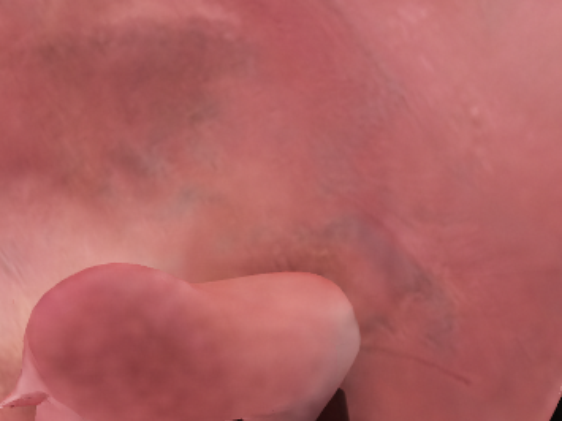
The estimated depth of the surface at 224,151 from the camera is 16 cm.
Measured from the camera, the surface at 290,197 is 16 cm away.
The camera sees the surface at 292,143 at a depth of 16 cm.
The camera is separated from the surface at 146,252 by 17 cm.
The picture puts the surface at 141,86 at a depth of 16 cm.
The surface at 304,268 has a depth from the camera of 16 cm.
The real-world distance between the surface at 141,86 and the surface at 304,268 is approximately 4 cm.
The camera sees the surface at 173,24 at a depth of 16 cm.
